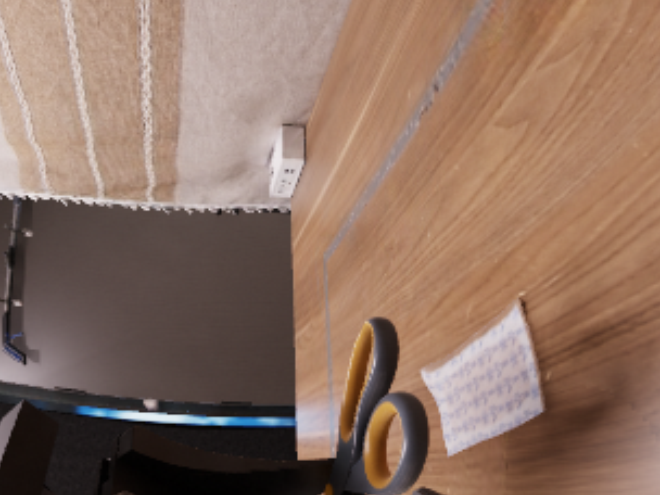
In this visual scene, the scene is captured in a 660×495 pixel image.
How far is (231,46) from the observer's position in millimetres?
690

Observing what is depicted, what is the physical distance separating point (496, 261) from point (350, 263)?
1.026 feet

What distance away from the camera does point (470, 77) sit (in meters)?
0.359

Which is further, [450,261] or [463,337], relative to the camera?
[450,261]

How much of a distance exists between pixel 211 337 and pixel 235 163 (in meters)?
1.181

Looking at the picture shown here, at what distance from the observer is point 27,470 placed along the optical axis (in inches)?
8.49

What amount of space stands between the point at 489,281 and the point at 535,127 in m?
0.104

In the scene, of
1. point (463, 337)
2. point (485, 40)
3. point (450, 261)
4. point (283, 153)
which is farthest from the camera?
point (283, 153)

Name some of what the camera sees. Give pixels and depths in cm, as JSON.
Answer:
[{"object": "white box", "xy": [289, 170], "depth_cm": 91.0}, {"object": "white rectangular packet", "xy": [502, 398], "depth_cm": 31.0}, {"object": "scissors", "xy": [359, 457], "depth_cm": 23.9}]

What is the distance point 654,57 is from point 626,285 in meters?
0.102

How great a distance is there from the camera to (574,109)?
0.829ft

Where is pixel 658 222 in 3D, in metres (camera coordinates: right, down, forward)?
(0.143, -0.004, 0.200)

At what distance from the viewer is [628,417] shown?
211 millimetres

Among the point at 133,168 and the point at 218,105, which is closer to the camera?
the point at 218,105

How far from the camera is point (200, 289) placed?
6.683 feet

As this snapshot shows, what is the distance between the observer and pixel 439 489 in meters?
0.378

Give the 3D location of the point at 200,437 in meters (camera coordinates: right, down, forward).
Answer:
(-0.449, 0.716, 1.833)

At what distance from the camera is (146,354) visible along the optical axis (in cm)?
192.1
